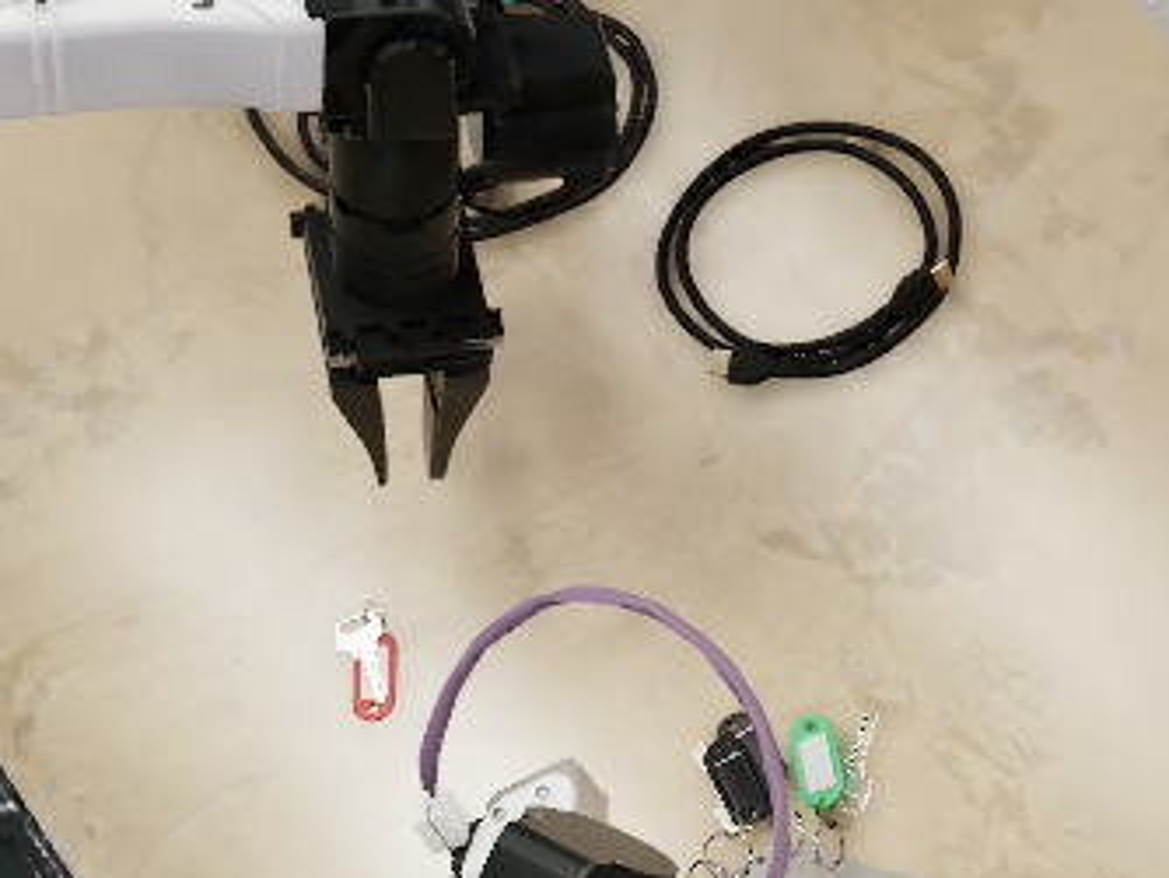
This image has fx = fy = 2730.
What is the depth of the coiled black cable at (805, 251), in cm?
141.0
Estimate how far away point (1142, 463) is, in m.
1.30
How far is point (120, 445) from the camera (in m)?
1.43
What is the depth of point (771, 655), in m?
1.30
